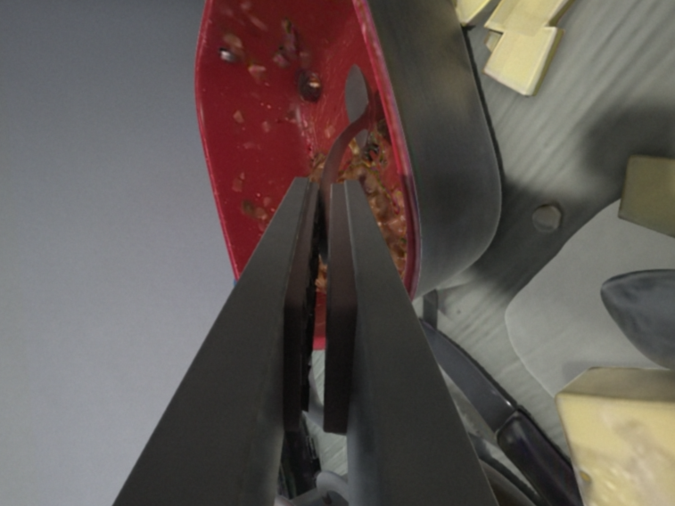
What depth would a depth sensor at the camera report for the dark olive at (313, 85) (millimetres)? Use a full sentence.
The scene depth at the dark olive at (313, 85) is 340 mm.
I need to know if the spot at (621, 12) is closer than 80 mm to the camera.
no
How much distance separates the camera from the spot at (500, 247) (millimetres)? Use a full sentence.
In camera coordinates, the spot at (500, 247) has a depth of 230 mm.
